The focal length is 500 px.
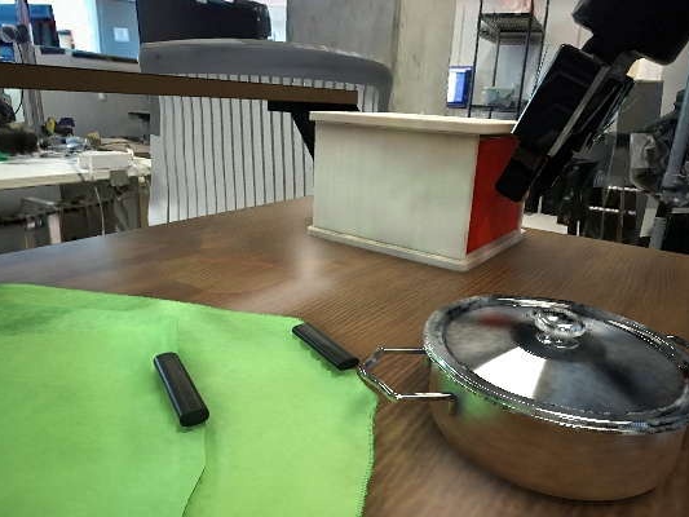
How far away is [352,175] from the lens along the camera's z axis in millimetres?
413

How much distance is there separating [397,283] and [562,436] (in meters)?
0.199

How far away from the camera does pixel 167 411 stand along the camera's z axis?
7.38 inches

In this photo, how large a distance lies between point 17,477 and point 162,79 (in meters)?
0.310

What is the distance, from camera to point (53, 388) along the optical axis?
195 millimetres

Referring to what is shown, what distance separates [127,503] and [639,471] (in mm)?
151

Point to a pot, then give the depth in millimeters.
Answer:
(490, 432), 159 millimeters

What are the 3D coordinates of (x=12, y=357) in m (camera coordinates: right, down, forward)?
(-0.138, 0.041, 0.216)

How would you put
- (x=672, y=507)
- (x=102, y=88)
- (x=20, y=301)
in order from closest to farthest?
(x=672, y=507), (x=20, y=301), (x=102, y=88)

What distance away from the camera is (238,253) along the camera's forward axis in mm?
391

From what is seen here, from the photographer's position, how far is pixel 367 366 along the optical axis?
0.181 metres

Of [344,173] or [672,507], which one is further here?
[344,173]

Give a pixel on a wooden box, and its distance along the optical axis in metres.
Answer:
(394,175), 0.389 metres

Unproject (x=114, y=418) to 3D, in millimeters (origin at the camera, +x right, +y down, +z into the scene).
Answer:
(-81, 56, 181)

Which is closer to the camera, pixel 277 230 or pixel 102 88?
pixel 102 88

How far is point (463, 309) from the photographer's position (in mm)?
216

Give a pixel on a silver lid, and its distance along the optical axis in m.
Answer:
(654, 387), 0.161 m

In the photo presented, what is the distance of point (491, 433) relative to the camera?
159mm

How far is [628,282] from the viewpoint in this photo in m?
0.361

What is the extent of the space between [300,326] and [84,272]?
0.173 m
